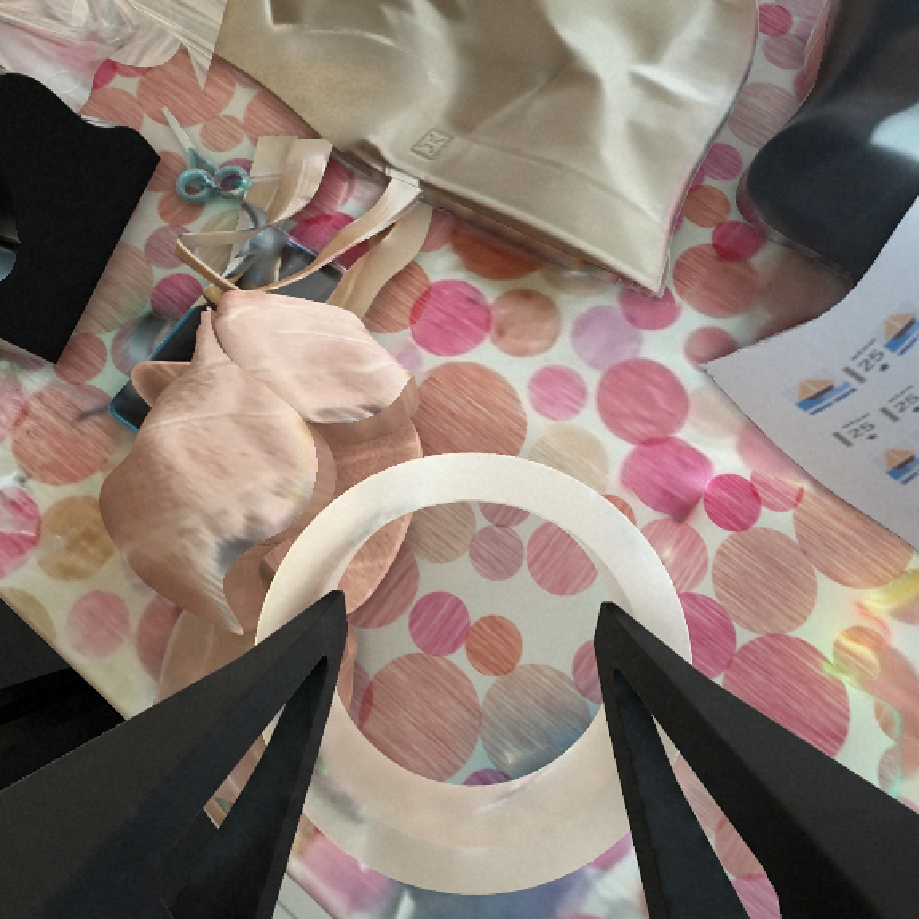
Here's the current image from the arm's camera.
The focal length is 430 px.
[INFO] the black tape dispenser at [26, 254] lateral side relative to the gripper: left
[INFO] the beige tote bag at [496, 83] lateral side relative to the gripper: right
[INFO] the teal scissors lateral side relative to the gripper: left
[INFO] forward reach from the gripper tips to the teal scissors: 297 mm
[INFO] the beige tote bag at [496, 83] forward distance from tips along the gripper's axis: 316 mm
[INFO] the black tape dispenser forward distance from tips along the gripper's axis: 192 mm
